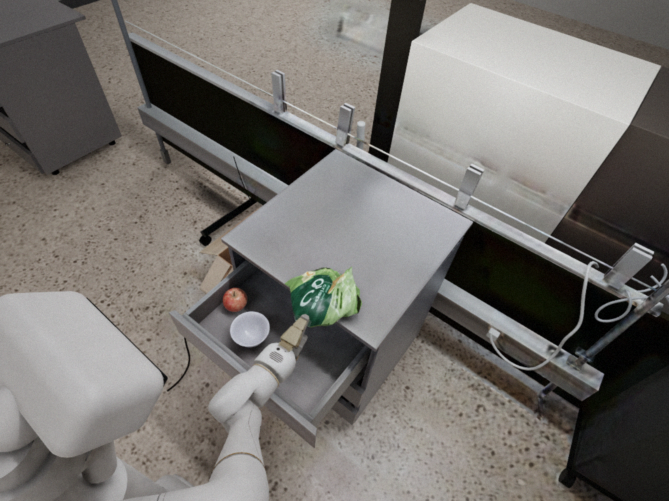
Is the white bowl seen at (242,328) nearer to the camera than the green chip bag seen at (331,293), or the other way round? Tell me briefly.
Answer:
The nearer one is the green chip bag.
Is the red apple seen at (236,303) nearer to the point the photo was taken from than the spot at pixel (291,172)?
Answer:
Yep
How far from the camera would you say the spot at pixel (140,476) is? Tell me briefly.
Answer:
About 2.8 feet.
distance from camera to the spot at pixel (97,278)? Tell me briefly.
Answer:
About 6.9 feet from the camera.
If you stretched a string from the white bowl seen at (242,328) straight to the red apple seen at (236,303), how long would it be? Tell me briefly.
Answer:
Around 0.3 feet, point to point.
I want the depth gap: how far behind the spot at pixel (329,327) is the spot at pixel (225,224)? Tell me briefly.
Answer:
The spot at pixel (225,224) is farther by 3.3 feet.
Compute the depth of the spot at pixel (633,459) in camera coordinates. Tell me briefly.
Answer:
Close to 4.4 feet.
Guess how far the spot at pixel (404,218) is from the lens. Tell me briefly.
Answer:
The camera is 4.6 feet from the spot at pixel (404,218).
